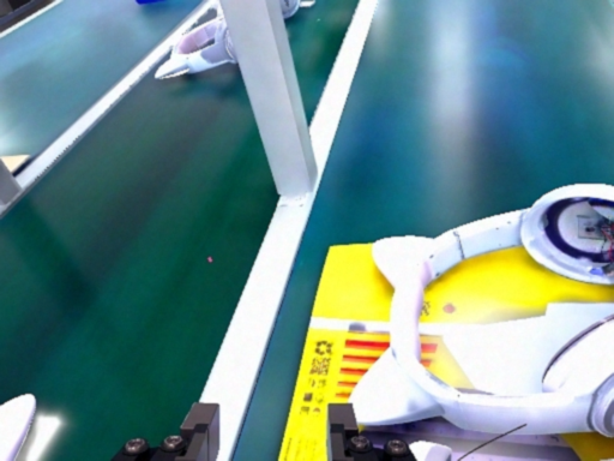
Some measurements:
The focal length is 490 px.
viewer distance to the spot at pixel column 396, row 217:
0.503 m
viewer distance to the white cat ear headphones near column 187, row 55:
0.880 m
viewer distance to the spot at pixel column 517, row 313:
0.386 m
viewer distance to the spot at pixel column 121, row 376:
0.423 m
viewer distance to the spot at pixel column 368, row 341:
0.393 m
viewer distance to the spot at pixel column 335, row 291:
0.439 m
